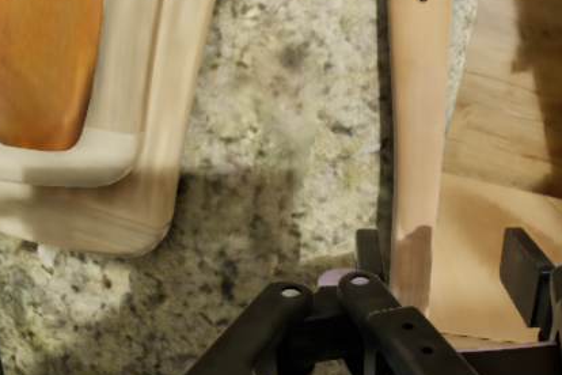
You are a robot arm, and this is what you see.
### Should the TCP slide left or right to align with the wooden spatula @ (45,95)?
Left.

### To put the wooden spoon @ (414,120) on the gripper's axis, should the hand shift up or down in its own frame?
Up.

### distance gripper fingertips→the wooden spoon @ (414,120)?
Around 2.6 inches.

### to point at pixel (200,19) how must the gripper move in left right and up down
Left by 4.0 inches; up by 3.5 inches.

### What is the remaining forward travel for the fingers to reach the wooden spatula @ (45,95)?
Around 1.0 inches.

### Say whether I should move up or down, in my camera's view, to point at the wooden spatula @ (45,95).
Up.

